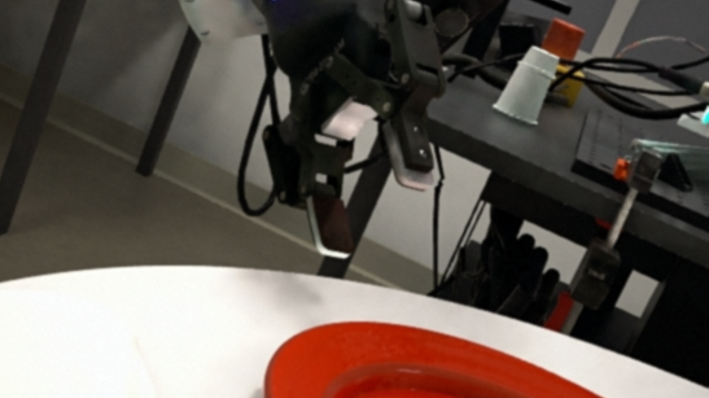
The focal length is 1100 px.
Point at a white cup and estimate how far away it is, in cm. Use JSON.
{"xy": [521, 96], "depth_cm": 102.3}
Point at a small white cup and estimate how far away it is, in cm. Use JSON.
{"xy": [535, 60], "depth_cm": 102.0}
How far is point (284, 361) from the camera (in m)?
0.47
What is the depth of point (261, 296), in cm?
59.6
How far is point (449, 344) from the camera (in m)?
0.57
